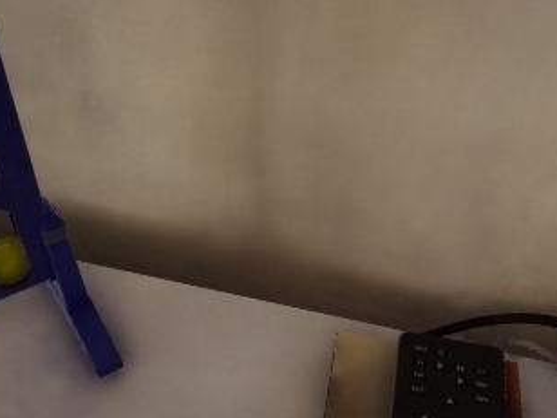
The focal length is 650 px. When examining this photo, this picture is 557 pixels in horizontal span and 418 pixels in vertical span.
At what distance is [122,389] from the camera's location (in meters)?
0.369

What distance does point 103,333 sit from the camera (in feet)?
1.240

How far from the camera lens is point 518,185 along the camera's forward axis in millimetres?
374

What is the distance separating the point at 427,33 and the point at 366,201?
0.120 meters

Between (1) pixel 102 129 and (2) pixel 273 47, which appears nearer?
(2) pixel 273 47

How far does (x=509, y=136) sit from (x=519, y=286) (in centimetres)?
12.1

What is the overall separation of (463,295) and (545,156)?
0.128 metres

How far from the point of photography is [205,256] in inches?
19.49

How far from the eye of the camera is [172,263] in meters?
0.512

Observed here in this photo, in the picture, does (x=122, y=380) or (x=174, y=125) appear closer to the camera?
(x=122, y=380)

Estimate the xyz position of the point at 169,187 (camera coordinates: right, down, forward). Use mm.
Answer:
(-76, -15, 455)

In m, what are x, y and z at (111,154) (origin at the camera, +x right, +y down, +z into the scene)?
(-0.114, -0.037, 0.450)

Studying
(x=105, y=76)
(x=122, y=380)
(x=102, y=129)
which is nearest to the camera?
(x=122, y=380)

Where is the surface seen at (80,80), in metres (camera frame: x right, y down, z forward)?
(-0.123, -0.079, 0.413)

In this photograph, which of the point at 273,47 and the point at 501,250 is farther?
the point at 501,250

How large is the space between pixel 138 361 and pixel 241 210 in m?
0.125

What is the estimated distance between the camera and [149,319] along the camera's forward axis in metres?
0.406

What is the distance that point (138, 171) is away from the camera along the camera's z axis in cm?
45.3

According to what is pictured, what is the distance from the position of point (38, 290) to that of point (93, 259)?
12.2 cm

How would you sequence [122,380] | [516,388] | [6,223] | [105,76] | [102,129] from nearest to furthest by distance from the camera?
[516,388] < [122,380] < [105,76] < [102,129] < [6,223]

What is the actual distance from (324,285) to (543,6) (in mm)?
247

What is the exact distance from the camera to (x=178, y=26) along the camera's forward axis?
36.7cm

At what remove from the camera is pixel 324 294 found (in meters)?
0.486
